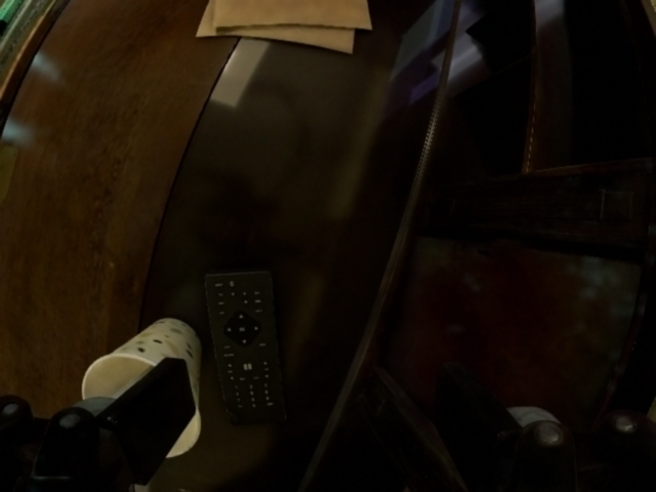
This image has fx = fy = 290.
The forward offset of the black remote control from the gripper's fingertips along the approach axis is one hundred forty-eight millimetres.
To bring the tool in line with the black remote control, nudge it left.
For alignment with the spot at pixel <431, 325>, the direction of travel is right.
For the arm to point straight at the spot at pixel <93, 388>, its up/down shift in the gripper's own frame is sixty millimetres down.
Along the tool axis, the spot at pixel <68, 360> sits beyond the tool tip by one hundred thirty-six millimetres.
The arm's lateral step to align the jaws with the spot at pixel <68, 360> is three hundred millimetres to the left.
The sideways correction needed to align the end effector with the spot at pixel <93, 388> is one hundred sixty-one millimetres to the left.
